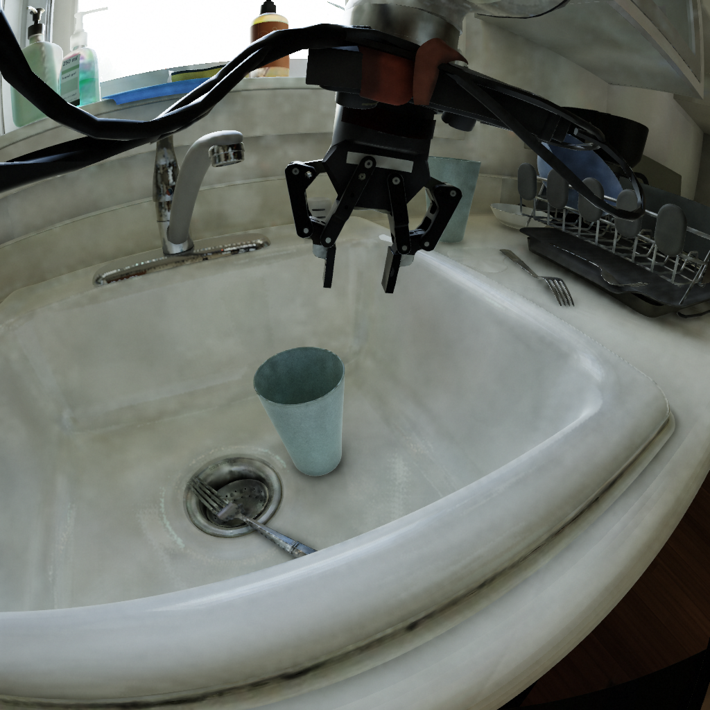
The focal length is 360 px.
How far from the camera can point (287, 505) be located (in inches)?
14.15

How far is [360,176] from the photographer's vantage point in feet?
0.788

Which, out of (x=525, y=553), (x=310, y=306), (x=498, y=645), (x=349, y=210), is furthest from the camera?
(x=310, y=306)

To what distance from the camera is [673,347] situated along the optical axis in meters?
0.275

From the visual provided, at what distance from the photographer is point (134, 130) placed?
63 millimetres

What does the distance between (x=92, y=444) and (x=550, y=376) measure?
550mm

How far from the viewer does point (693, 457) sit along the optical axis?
0.527 ft

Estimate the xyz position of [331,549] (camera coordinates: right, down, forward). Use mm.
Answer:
(-9, 74, 124)

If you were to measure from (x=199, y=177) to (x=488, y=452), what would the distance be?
38.8cm

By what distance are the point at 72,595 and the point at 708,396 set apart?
62.8 centimetres

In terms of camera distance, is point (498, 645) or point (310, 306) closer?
point (498, 645)

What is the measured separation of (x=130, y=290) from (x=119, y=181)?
8.66 inches

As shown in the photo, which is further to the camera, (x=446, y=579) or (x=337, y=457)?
(x=337, y=457)

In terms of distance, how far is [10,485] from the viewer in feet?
0.771

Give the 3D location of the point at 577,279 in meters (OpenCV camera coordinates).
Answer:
(0.300, -0.102, 0.416)

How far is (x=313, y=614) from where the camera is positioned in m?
0.099

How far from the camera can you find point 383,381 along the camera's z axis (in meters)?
0.502
